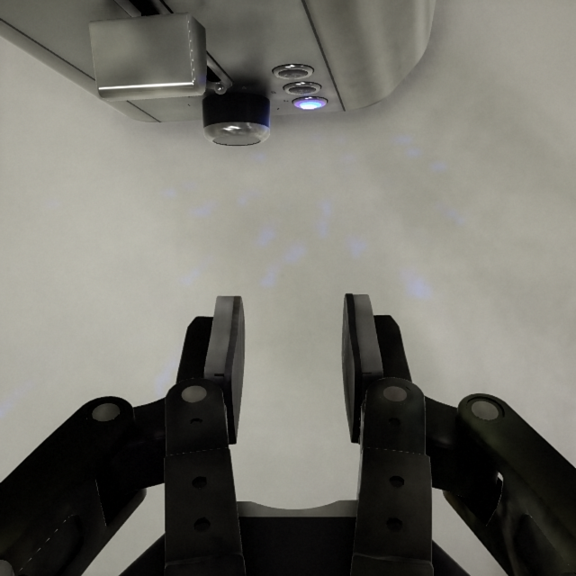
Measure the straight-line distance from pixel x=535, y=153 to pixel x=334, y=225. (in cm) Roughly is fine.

9 cm

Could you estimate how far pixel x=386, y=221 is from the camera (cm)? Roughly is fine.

30 cm

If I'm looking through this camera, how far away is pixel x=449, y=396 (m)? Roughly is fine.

0.30 m

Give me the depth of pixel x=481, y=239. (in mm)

295 mm

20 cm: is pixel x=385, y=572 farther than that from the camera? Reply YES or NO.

NO

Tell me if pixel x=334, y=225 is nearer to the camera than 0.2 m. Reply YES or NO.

NO

